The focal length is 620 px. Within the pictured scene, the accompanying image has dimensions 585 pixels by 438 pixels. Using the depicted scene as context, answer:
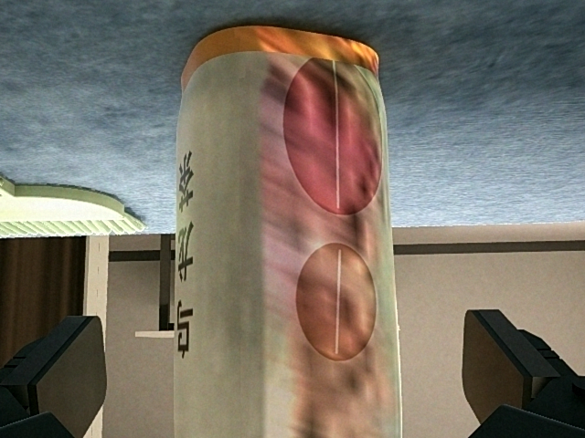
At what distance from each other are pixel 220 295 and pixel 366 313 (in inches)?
1.60

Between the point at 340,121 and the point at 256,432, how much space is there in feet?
0.290

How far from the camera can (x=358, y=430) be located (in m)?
0.163

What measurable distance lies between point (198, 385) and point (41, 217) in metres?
0.266

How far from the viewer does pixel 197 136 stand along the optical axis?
0.179 m

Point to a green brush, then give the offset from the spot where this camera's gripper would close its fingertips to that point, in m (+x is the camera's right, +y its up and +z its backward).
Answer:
[55, 203], offset (-0.140, 0.040, -0.218)

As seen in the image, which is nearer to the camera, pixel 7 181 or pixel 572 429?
pixel 572 429

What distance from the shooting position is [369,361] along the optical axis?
0.552 ft

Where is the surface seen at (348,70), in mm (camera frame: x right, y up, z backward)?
(17, 45, -186)

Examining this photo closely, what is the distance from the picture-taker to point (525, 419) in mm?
83

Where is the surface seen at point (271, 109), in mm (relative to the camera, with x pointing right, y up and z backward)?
(-6, 31, -173)

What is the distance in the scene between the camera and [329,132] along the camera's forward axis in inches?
7.00

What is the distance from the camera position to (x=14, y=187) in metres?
0.348

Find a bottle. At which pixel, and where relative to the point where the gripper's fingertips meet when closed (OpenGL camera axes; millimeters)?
(325, 250), offset (11, 21, -18)

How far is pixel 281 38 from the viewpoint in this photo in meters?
0.181

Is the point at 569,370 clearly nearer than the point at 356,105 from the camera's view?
Yes

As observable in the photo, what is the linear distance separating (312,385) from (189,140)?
8.0 centimetres

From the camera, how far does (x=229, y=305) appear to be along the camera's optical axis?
162 mm

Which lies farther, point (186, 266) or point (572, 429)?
point (186, 266)
